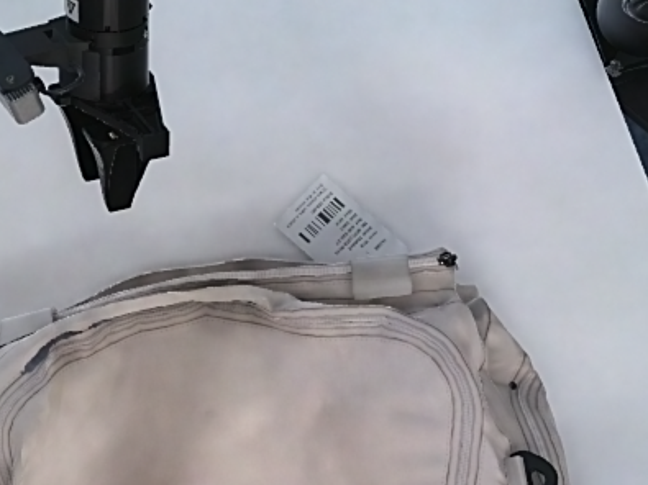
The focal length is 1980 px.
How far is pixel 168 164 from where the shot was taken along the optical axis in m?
1.510

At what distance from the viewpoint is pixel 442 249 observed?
1.321 meters

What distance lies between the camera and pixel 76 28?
1.327 m

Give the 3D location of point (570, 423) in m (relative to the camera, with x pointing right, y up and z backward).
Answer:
(0.176, -0.130, -1.431)

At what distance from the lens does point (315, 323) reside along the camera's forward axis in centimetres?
128.4

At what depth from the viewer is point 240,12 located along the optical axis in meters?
1.544

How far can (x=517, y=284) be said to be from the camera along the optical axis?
1464 mm

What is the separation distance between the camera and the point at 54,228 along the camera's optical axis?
1501 mm

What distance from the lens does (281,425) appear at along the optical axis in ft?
4.291

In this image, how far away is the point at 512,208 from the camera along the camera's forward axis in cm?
148.2

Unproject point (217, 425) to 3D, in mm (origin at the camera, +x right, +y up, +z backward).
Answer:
(-70, -121, -1308)
